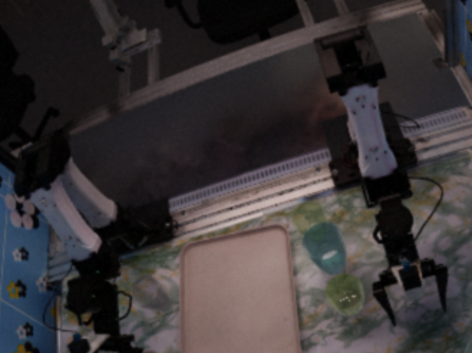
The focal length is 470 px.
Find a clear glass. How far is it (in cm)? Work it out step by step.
Location: (141, 293)
Edges: (135, 281), (164, 309)
Span in the image = sqrt((164 - 135)**2 + (309 - 281)**2) = 40 px
Physical span ~ 9.1 cm
Depth = focal length * physical span / span in the image = 470 * 9.1 / 40 = 106.9 cm
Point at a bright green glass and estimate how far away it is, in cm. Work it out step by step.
Location: (352, 294)
Edges: (331, 279), (361, 309)
Span in the image = sqrt((361 - 331)**2 + (309 - 279)**2) = 42 px
Physical span ~ 8.2 cm
Depth = focal length * physical span / span in the image = 470 * 8.2 / 42 = 91.8 cm
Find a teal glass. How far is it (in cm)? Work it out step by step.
Location: (322, 241)
Edges: (309, 228), (345, 264)
Span in the image = sqrt((345 - 309)**2 + (264 - 228)**2) = 51 px
Physical span ~ 10.5 cm
Depth = focal length * physical span / span in the image = 470 * 10.5 / 51 = 96.8 cm
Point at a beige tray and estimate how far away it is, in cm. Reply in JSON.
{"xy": [218, 323], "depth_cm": 101.7}
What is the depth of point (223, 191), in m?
1.167
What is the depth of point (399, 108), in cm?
111.7
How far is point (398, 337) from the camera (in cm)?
89.2
